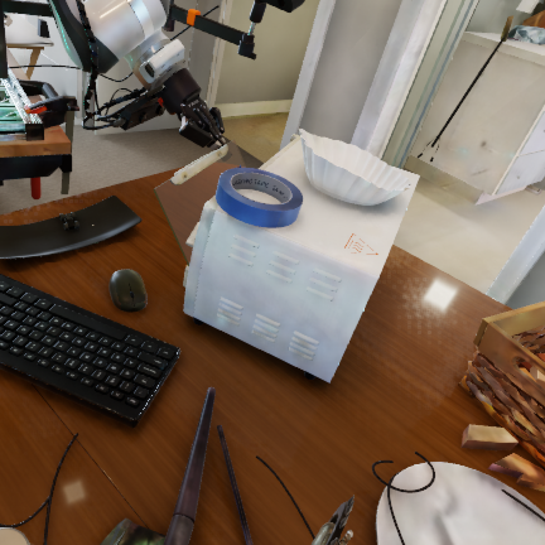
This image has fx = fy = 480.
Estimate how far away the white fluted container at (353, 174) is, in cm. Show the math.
True size ≈ 13.9 cm
Edges: (304, 158), (404, 191)
Apparent size = √((404 − 304)² + (191 − 158)²) = 105 px
Distance from the camera = focal length × true size / apparent size = 480 × 13.9 / 105 = 63.5 cm
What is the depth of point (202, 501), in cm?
50.4
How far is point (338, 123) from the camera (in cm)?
256.0
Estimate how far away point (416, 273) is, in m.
0.931
